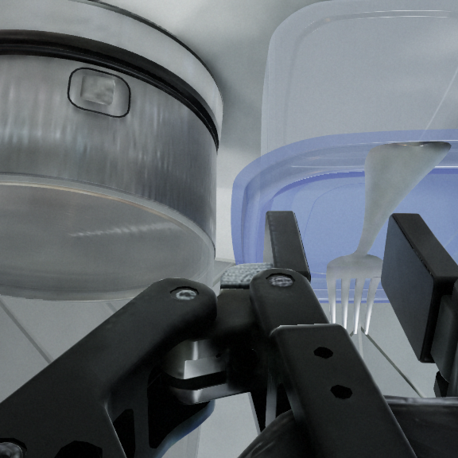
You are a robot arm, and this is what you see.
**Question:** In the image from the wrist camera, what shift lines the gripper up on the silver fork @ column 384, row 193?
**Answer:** Right by 2.1 cm and up by 0.1 cm.

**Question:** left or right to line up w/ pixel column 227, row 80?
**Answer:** Left.

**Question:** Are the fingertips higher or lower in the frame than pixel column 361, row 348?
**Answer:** Higher.

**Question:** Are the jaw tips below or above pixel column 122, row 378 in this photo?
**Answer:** Above.

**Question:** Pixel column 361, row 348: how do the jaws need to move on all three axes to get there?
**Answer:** Right by 9.3 cm, down by 22.6 cm and forward by 28.0 cm.

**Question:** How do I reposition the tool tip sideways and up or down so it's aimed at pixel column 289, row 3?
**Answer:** Left by 0.5 cm and up by 5.3 cm.

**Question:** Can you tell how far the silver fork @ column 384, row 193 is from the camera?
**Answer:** 19.7 cm.

